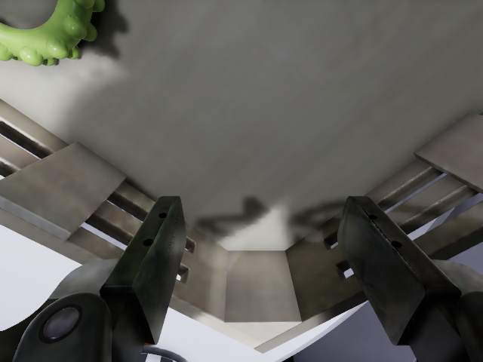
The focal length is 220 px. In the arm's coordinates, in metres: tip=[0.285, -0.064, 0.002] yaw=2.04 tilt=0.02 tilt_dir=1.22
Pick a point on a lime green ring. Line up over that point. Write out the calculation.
Lime green ring: at (31, 47)
Spot straight below the gripper: (253, 161)
Gap right in the image ≈ -0.090 m
Gap up in the image ≈ 0.056 m
Image right, in the arm's axes = (cos(yaw), sin(yaw)) = (cos(2.04), sin(2.04)) = (-0.452, 0.892)
Image up, in the arm's axes = (-sin(yaw), cos(yaw)) = (-0.892, -0.452)
Move = gap right × image right + gap up × image up = -0.090 × (-0.452, 0.892) + 0.056 × (-0.892, -0.452) = (-0.009, -0.106) m
New position = tip + move = (0.285, -0.064) + (-0.009, -0.106) = (0.276, -0.170) m
Distance to move = √((-0.009)² + (-0.106)²) = 0.106 m
Lined up to begin with (within 0.02 m)? 0.106 ≥ 0.02, so no
